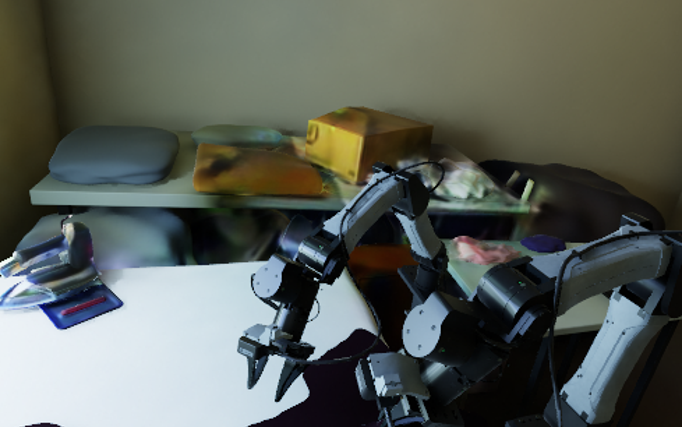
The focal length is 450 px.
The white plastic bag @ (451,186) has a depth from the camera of 1.89 m.
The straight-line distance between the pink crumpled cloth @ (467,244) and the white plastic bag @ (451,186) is 0.37 m.
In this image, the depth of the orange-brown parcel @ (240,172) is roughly 1.74 m.
